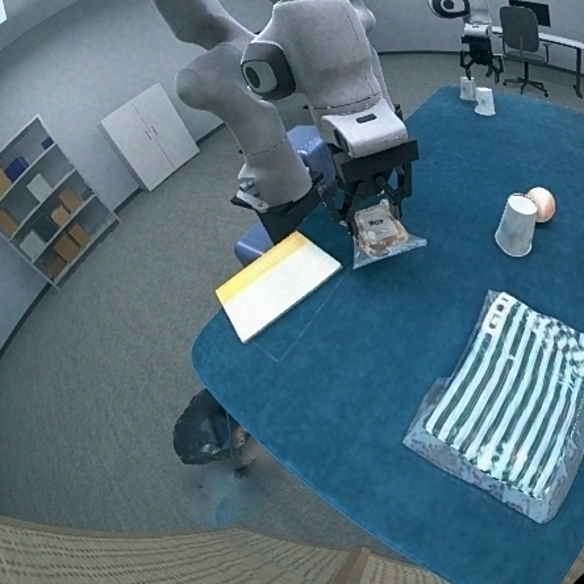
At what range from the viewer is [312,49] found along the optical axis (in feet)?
0.670

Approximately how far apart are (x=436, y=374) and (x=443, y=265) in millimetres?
185

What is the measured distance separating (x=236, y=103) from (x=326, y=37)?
31.8 centimetres

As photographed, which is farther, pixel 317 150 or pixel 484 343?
pixel 317 150

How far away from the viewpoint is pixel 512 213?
1.110 feet

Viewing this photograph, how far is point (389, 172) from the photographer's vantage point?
350 millimetres

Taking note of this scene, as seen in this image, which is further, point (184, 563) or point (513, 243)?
point (184, 563)

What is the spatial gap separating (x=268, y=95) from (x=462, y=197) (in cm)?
42.7

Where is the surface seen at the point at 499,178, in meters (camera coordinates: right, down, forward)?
(0.462, -0.247, 0.485)

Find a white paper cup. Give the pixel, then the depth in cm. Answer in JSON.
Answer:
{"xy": [521, 224], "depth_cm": 33.3}

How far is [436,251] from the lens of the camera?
44.3 centimetres

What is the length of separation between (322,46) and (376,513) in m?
0.499

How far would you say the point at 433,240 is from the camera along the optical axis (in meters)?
0.459

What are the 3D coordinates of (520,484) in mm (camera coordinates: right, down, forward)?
(254, 217, 195)

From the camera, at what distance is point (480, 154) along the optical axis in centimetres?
54.9

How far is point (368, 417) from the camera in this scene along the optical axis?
334mm

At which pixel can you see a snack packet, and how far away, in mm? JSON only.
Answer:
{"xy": [386, 229], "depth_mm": 408}

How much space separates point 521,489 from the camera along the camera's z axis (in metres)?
0.193

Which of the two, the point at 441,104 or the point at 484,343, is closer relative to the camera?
the point at 484,343
